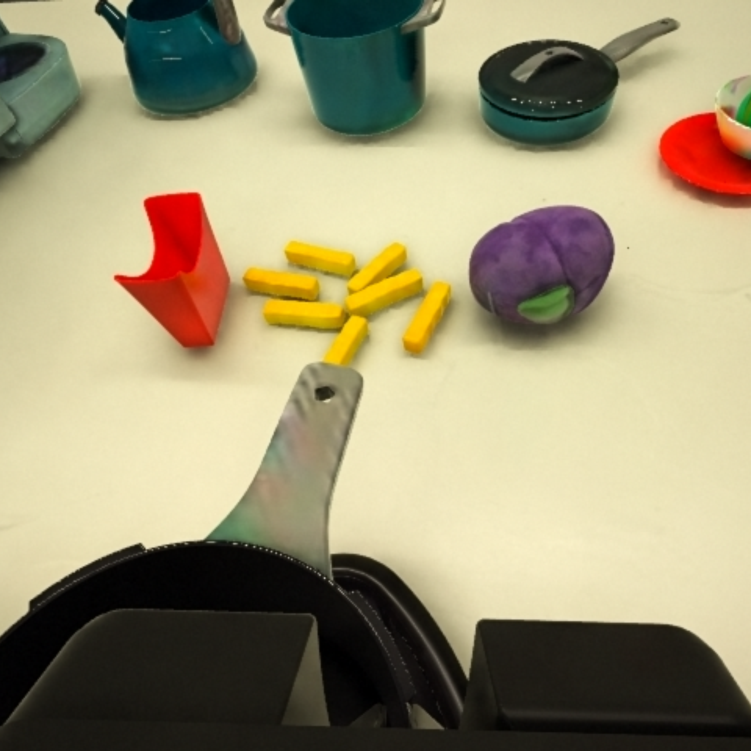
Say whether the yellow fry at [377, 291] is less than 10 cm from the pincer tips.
no
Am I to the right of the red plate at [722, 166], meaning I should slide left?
no
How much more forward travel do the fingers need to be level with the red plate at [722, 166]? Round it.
about 33 cm
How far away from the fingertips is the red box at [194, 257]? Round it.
about 32 cm
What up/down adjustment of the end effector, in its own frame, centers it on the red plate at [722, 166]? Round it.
14 cm up
